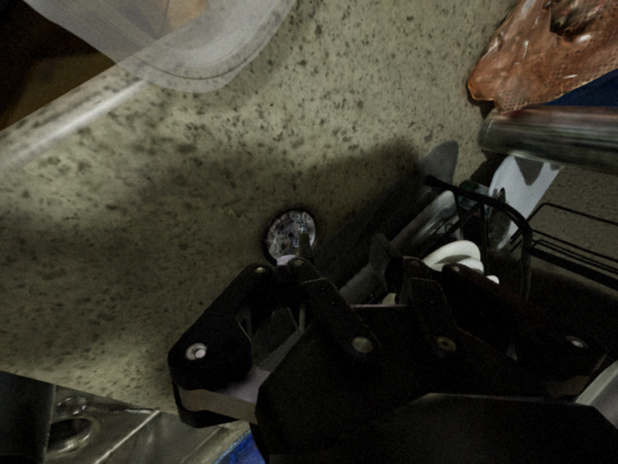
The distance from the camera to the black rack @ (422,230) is 378 millimetres.
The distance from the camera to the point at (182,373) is 68 millimetres.
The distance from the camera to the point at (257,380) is 74 millimetres.
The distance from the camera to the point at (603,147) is 288 millimetres.
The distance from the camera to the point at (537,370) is 82 millimetres.
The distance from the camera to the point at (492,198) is 317 millimetres.
